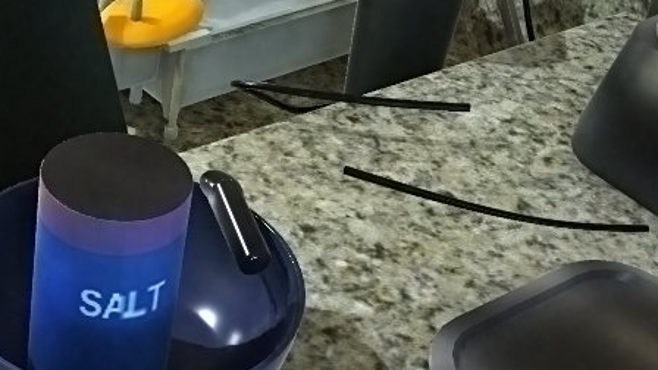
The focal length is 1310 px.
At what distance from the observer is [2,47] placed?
0.82m

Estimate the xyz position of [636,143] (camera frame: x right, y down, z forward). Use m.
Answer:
(0.205, -0.028, 0.886)

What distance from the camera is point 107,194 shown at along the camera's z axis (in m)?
0.59

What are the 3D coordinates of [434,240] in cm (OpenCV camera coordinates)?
(6.5, 3.4, 82.3)

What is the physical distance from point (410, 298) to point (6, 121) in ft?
0.92

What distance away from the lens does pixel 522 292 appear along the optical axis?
68.5cm

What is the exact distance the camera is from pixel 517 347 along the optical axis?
0.65 metres

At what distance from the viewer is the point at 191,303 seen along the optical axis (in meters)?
0.72

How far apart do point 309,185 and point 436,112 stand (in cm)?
14.9

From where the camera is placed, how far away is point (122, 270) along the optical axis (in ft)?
1.95

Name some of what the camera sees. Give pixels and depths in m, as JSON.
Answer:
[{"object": "blue salt container", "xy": [110, 228], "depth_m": 0.579}]

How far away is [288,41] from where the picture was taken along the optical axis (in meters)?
1.13

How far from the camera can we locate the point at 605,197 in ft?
2.95
